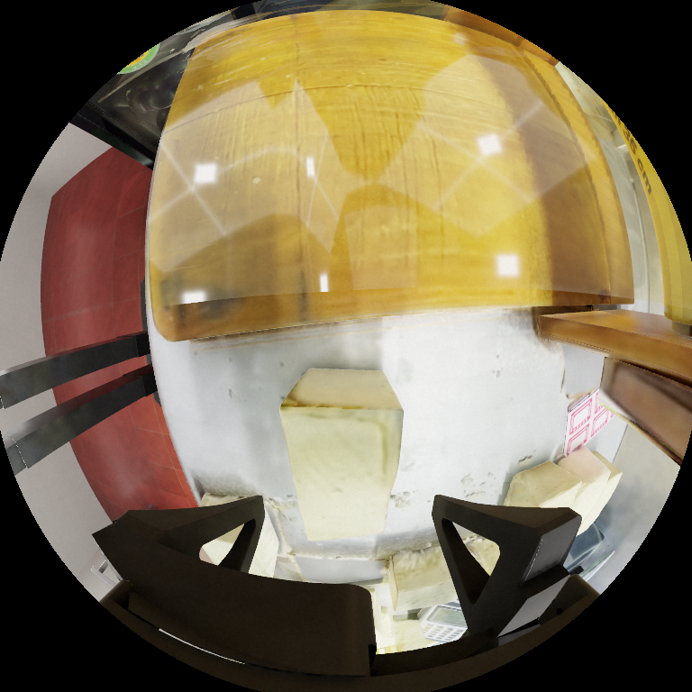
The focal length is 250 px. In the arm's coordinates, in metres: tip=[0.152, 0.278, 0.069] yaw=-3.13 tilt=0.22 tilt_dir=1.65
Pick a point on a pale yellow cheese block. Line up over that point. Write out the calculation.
Pale yellow cheese block: at (591, 475)
Spot straight below the gripper: (347, 482)
Offset right in the image ≈ 0.275 m
Offset up in the image ≈ -0.068 m (as if seen from straight overhead; perspective puts the point's pixel above the landing spot)
Image right, in the arm's axes = (cos(yaw), sin(yaw)) = (cos(-3.13), sin(-3.13)) = (-1.000, -0.012)
Image up, in the arm's axes = (-sin(yaw), cos(yaw)) = (0.012, -1.000)
Move = offset right × image right + offset up × image up = 0.275 × (-1.000, -0.012) + (-0.068) × (0.012, -1.000) = (-0.276, 0.065) m
New position = tip + move = (0.152, 0.278) + (-0.276, 0.065) = (-0.124, 0.343) m
Length of the move = √((-0.276)² + 0.065²) = 0.284 m
Lined up already (within 0.02 m)? 0.284 ≥ 0.02, so no
